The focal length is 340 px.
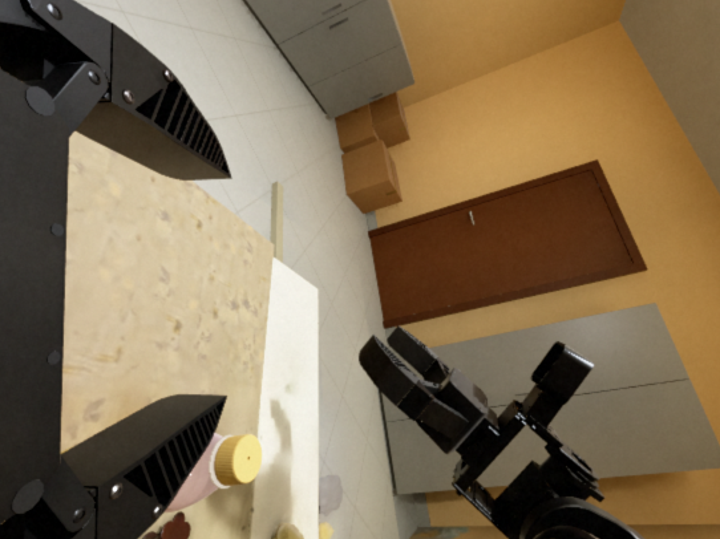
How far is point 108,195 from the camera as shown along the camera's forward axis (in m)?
0.396

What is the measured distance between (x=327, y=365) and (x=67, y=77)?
1.982 metres

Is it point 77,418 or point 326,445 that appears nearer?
point 77,418

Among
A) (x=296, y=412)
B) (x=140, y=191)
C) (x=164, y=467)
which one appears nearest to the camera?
(x=164, y=467)

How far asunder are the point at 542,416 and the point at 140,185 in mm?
516

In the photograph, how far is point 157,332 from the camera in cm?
40.7

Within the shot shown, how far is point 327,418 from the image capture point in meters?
1.826

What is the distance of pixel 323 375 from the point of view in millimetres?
1905

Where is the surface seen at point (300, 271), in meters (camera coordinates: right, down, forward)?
(-0.333, 0.011, 1.972)

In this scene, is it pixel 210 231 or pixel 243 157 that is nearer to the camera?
pixel 210 231

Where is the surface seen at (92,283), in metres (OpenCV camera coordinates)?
(-0.266, 0.014, 0.357)

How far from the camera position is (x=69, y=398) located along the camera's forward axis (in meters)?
0.316

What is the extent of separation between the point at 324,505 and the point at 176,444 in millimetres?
1777

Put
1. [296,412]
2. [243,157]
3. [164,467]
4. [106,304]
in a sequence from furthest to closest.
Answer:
1. [243,157]
2. [296,412]
3. [106,304]
4. [164,467]

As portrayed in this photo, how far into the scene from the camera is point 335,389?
1.985 m

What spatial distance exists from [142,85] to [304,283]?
65.1cm

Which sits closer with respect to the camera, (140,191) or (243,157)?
(140,191)

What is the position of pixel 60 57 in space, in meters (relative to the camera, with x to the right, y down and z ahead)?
(-0.075, -0.053, 0.090)

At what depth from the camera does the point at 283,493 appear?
525 mm

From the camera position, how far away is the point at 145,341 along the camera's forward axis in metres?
0.391

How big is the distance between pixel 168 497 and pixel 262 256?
53.5 cm

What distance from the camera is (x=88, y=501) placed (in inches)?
3.53

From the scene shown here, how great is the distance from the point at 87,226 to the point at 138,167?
4.39 inches
